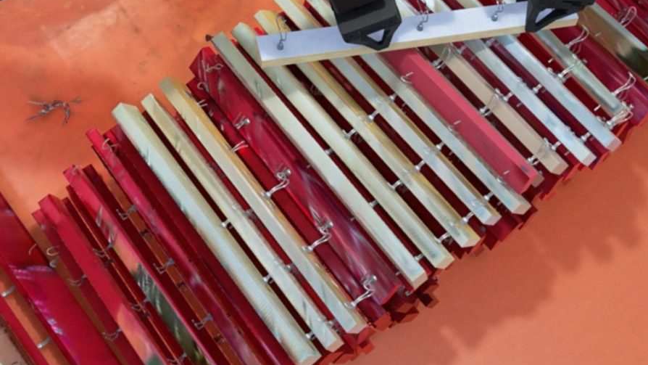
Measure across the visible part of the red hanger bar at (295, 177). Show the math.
Real size ≈ 36.6 cm
Edges: (196, 56), (391, 295)
Size in pixels = √((391 − 196)² + (295 − 56)²) = 308 px
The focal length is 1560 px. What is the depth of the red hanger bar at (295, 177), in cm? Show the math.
Distance from the camera = focal length × real size ÷ size in pixels = 1560 × 36.6 ÷ 308 = 185.4 cm
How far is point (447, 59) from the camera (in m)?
1.836
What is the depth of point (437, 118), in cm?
179.5
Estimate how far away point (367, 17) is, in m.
1.675
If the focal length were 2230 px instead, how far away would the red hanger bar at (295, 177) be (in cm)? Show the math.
Distance from the camera = focal length × real size ÷ size in pixels = 2230 × 36.6 ÷ 308 = 265.0 cm
